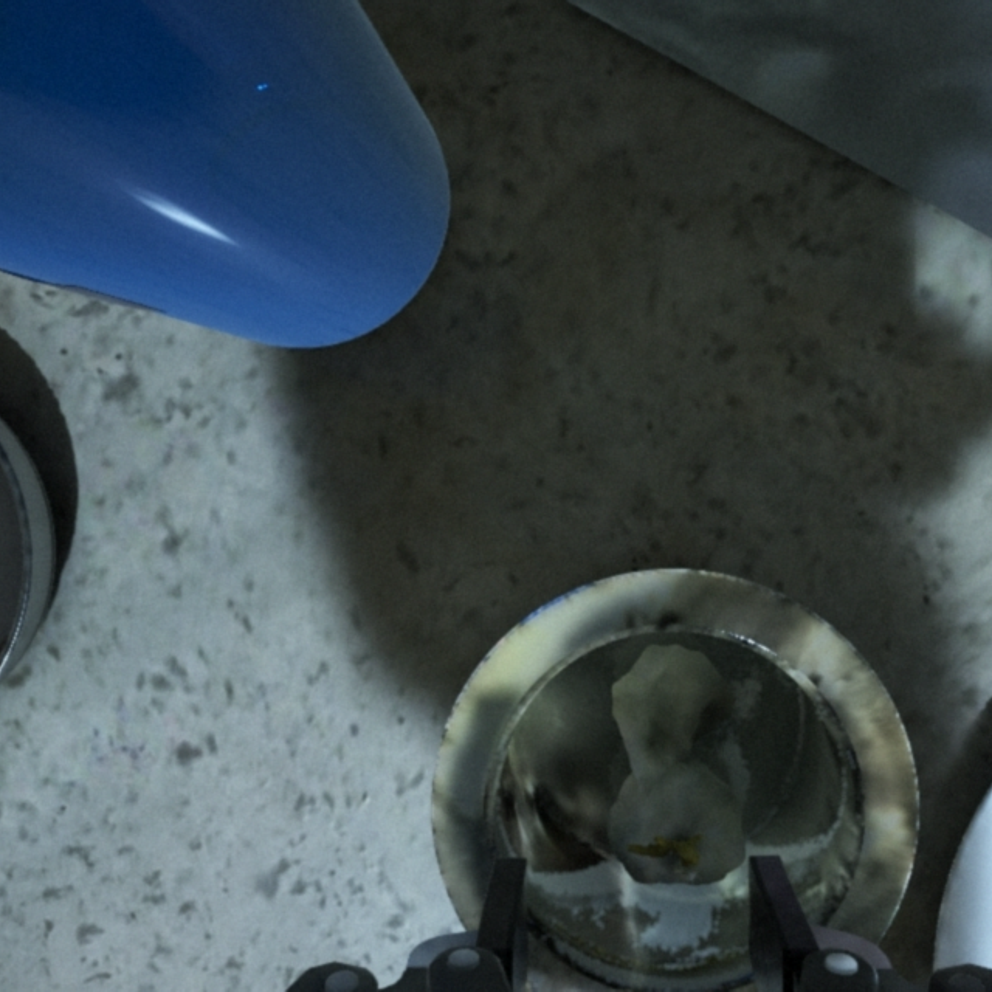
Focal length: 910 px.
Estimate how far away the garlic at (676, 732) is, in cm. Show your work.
True size ~ 6.7 cm
Edge pixels: (676, 644), (676, 883)
Size in the image = 883 - 644 = 239 px
Distance from the camera = focal length * true size / size in the image = 910 * 6.7 / 239 = 25.5 cm
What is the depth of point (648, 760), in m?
0.270
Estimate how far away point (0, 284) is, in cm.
29.6
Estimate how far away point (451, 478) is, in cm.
29.4
